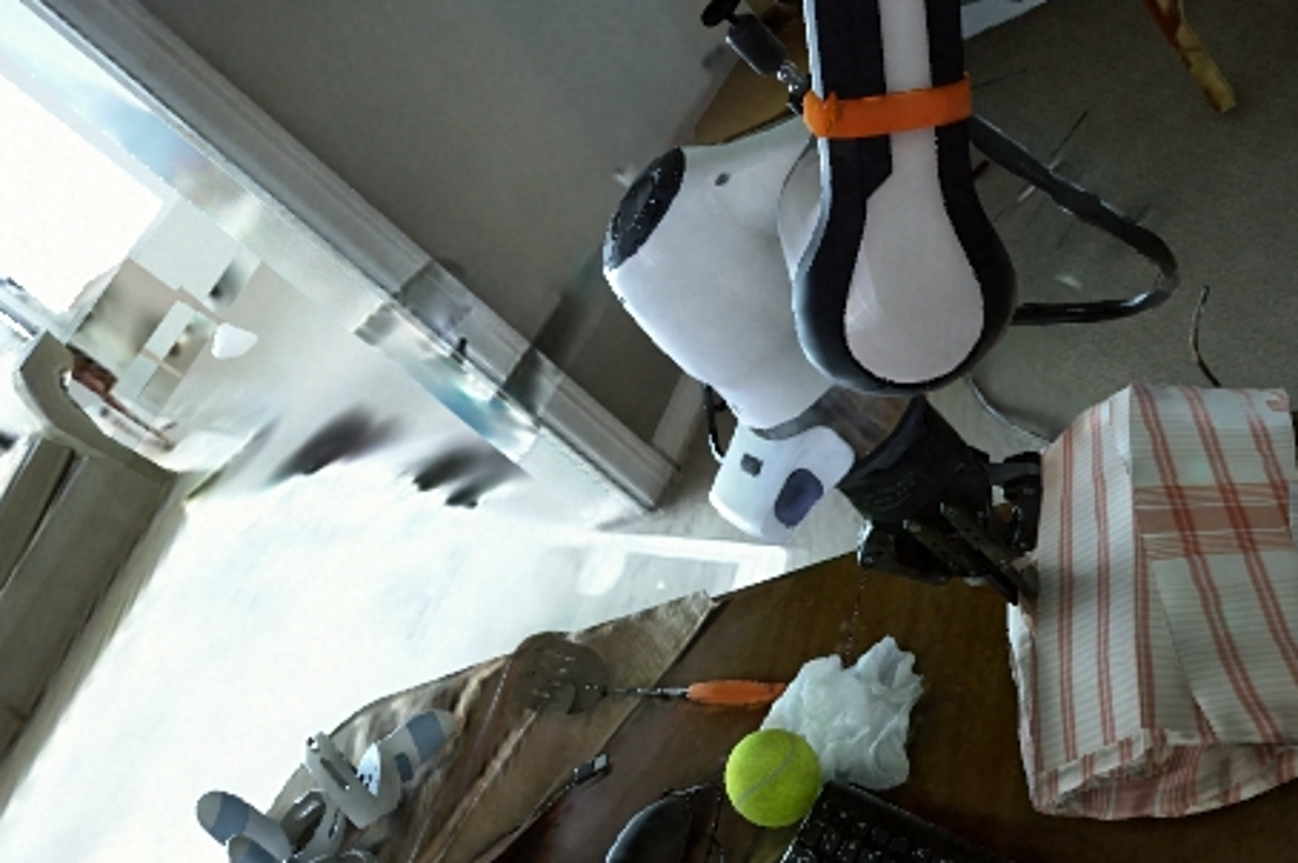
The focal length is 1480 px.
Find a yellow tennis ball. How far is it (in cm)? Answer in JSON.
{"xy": [776, 758], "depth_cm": 97.0}
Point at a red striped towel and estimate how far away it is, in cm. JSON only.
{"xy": [1165, 498], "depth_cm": 88.5}
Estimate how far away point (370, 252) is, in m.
2.62
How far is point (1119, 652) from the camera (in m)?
0.83
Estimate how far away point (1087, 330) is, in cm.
246.1
